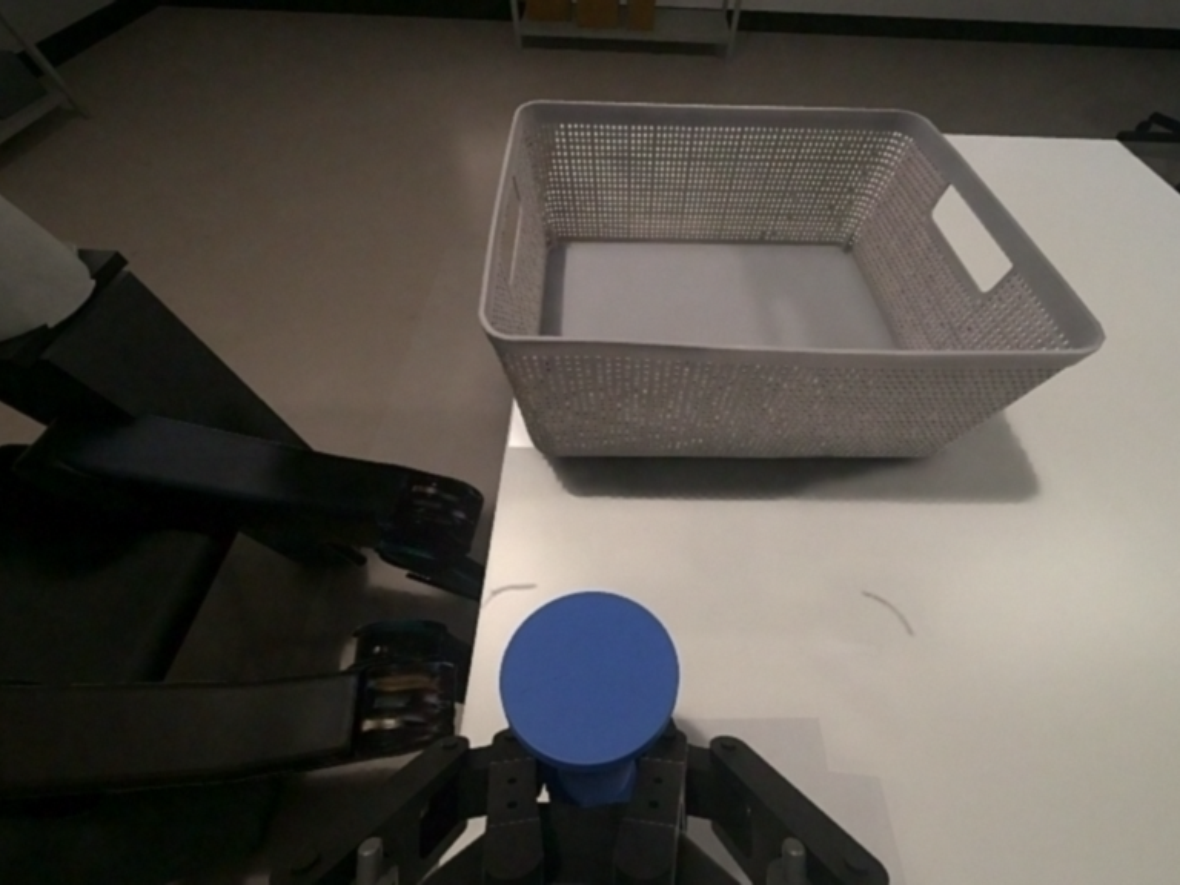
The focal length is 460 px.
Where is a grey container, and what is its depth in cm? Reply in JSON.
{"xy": [819, 306], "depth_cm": 43.1}
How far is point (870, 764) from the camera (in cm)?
24.5
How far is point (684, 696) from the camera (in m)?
0.260
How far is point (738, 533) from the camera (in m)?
0.313
